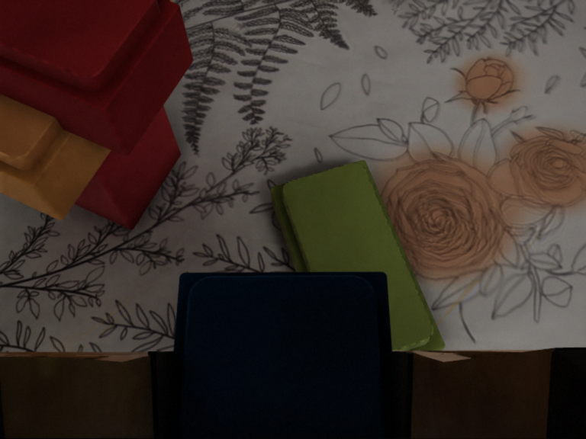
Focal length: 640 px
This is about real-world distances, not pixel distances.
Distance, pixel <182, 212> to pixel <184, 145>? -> Best guess: 2.5 centimetres.
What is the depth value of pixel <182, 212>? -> I'd estimate 20.8 centimetres.
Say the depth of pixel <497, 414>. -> Estimated at 5.1 centimetres.
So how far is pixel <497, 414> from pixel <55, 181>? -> I get 13.0 centimetres.
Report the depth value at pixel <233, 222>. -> The camera is 20.6 centimetres from pixel <233, 222>.
